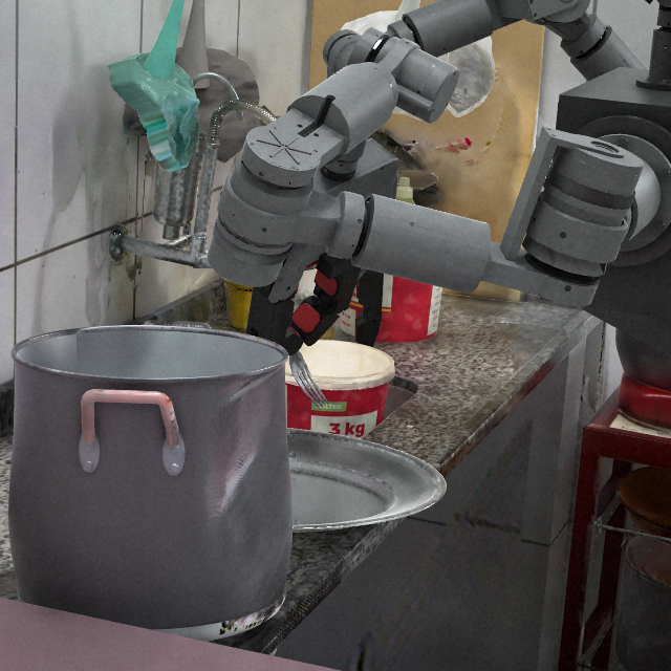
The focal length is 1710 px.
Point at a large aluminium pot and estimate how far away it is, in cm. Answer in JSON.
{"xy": [143, 499], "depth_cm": 153.8}
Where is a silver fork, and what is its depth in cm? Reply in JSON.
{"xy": [299, 363], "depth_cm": 217.3}
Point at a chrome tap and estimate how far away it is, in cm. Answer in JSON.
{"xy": [174, 196], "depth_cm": 237.1}
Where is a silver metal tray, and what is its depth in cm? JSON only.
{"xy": [398, 489], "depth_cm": 197.0}
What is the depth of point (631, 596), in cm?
274.5
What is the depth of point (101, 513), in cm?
154.2
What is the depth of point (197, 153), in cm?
236.3
